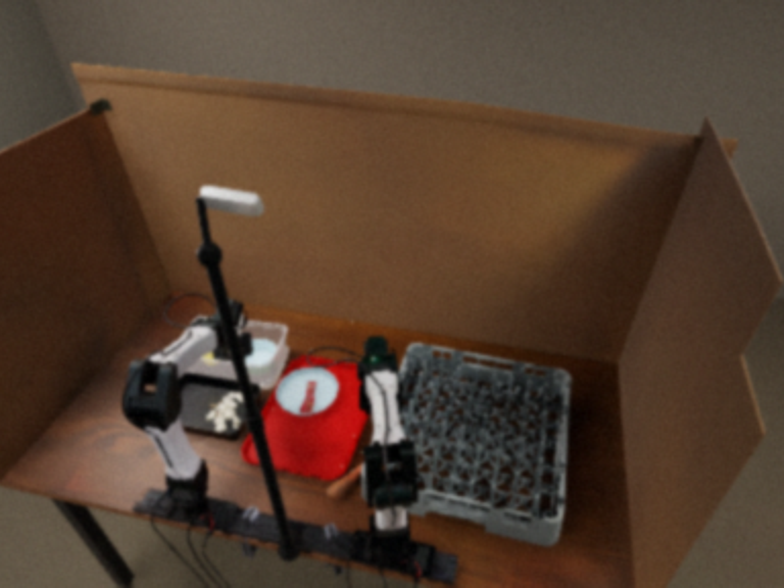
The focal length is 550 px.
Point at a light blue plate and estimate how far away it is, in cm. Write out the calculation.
Position in the image: (327, 382)
Endpoints: (275, 392), (336, 392)
Span in pixels = 336 - 275 = 61 px
Actual span ≈ 18.3 cm
Distance = focal length × actual span / span in pixels = 550 × 18.3 / 61 = 165.0 cm
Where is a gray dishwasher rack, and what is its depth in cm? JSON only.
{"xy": [427, 503], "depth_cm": 134.3}
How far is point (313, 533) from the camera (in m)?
1.319
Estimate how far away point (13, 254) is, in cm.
140.6
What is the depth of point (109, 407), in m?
1.635
